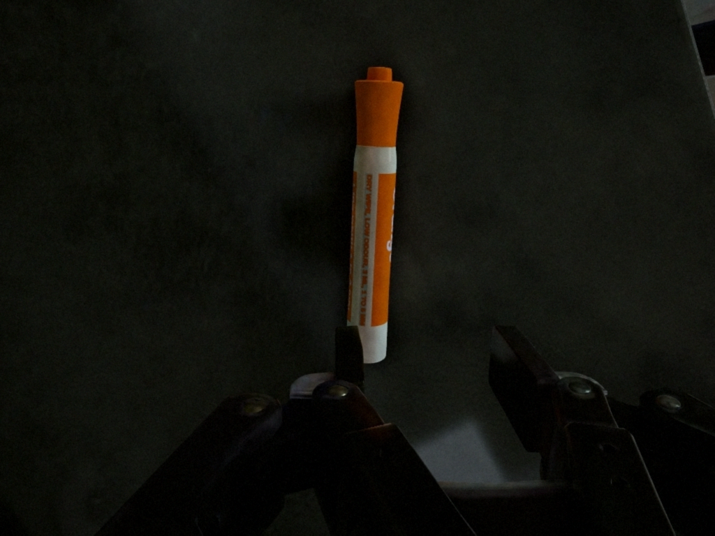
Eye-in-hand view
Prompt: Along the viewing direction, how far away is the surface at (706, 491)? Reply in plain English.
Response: The distance from the camera to the surface at (706, 491) is 116mm.

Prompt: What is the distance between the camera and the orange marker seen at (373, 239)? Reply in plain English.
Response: The orange marker seen at (373, 239) is at a depth of 210mm.

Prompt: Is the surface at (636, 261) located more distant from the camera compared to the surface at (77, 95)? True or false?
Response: True.

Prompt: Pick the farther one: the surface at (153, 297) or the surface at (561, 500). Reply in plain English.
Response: For the surface at (153, 297) versus the surface at (561, 500), the deeper object is the surface at (153, 297).

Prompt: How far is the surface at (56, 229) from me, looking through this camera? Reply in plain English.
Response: In this image, the depth of the surface at (56, 229) is roughly 220mm.

